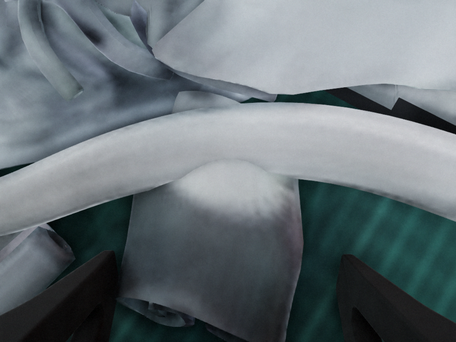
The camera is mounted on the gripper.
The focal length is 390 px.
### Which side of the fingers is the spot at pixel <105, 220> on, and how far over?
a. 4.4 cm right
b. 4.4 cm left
b

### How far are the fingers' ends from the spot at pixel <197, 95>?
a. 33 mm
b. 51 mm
b

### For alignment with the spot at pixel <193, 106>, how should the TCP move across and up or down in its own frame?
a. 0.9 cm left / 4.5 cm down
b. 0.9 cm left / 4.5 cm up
b

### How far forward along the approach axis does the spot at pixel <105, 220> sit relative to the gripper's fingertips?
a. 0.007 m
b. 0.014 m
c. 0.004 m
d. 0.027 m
d

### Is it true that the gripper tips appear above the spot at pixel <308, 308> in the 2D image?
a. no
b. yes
b

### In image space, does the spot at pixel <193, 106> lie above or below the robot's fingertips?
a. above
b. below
a

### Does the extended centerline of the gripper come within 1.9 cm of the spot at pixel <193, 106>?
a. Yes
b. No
b

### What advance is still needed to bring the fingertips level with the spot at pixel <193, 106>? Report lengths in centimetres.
1.3 cm

